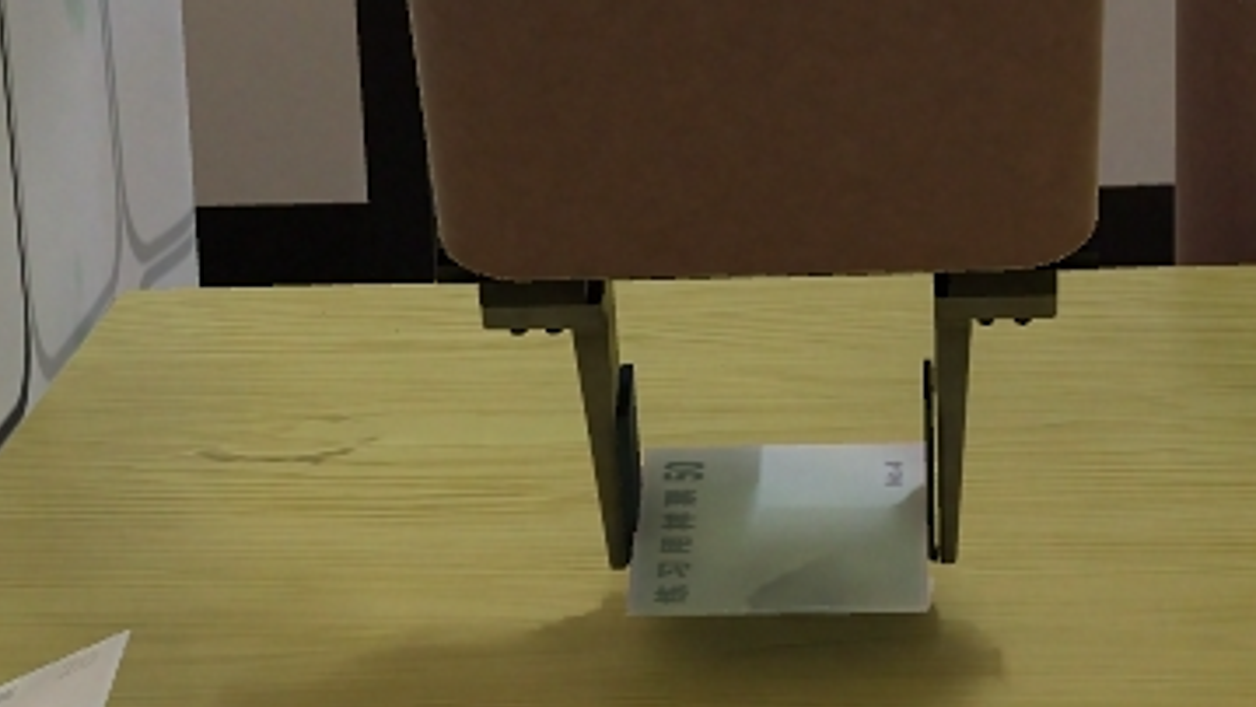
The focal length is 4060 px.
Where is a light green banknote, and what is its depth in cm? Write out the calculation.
Position in the image: (837, 540)
Edge pixels: (633, 532), (926, 526)
Span in pixels = √((926 − 633)² + (532 − 526)²) = 293 px
Physical span ≈ 6.8 cm
Depth = focal length × physical span ÷ span in pixels = 4060 × 6.8 ÷ 293 = 94.2 cm
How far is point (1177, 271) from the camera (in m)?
1.269
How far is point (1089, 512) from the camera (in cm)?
102.8
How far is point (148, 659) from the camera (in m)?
0.941
